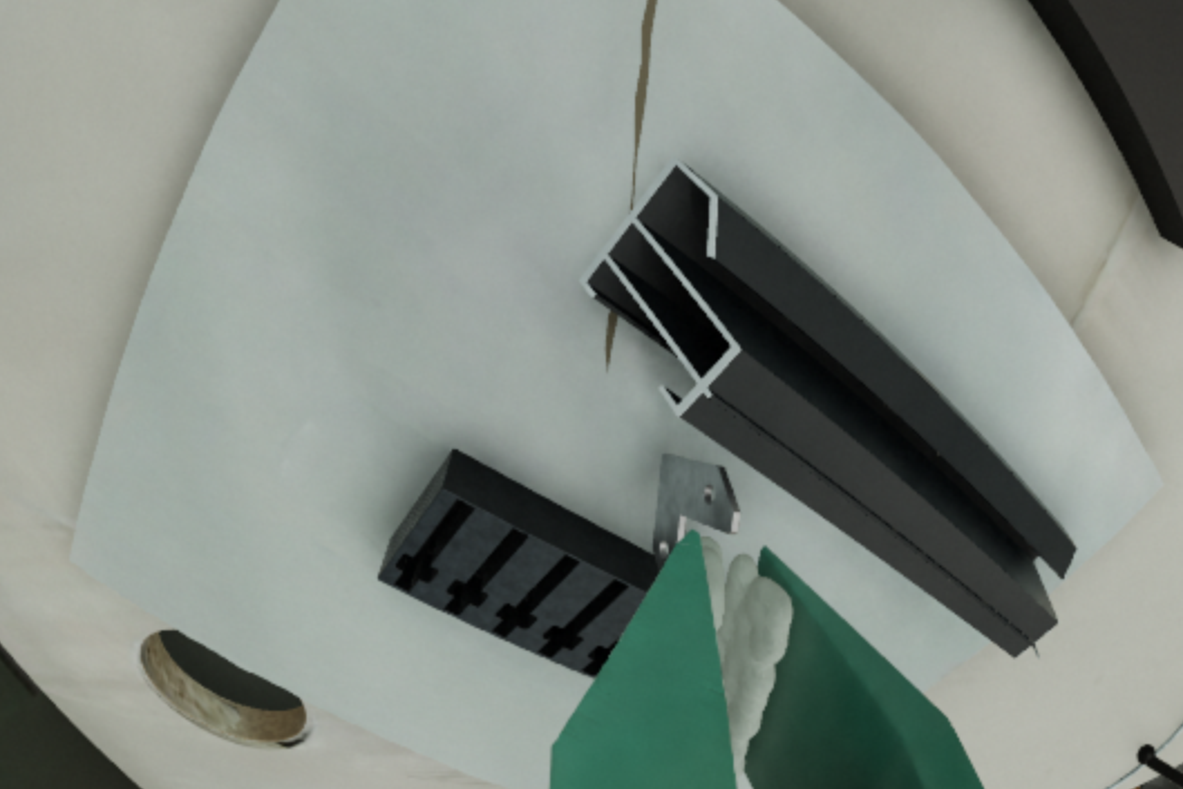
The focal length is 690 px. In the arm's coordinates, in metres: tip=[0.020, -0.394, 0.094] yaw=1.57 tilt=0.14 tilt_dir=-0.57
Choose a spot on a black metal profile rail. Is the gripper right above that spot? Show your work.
Black metal profile rail: at (759, 311)
Spot straight below the gripper: (601, 427)
Gap right in the picture ≈ 0.033 m
Gap up in the picture ≈ 0.032 m
Picture right, in the arm's axes = (cos(yaw), sin(yaw)) = (cos(1.57), sin(1.57)) = (0.001, 1.000)
Picture up, in the arm's axes = (-sin(yaw), cos(yaw)) = (-1.000, 0.001)
Move = gap right × picture right + gap up × picture up = 0.033 × (0.001, 1.000) + 0.032 × (-1.000, 0.001) = (-0.032, 0.033) m
Goal = tip + move = (0.020, -0.394) + (-0.032, 0.033) = (-0.012, -0.361) m
Distance to move = √((-0.032)² + 0.033²) = 0.046 m
Lined up (within 0.02 m)? 0.046 ≥ 0.02, so no
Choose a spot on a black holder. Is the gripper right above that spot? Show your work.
Black holder: at (560, 602)
Spot straight below the gripper: (601, 427)
Gap right in the picture ≈ -0.008 m
Gap up in the picture ≈ -0.043 m
Picture right, in the arm's axes = (cos(yaw), sin(yaw)) = (cos(1.57), sin(1.57)) = (0.001, 1.000)
Picture up, in the arm's axes = (-sin(yaw), cos(yaw)) = (-1.000, 0.001)
Move = gap right × picture right + gap up × picture up = -0.008 × (0.001, 1.000) + (-0.043) × (-1.000, 0.001) = (0.043, -0.008) m
Goal = tip + move = (0.020, -0.394) + (0.043, -0.008) = (0.063, -0.402) m
Distance to move = √(0.043² + (-0.008)²) = 0.044 m
Lined up (within 0.02 m)? 0.044 ≥ 0.02, so no
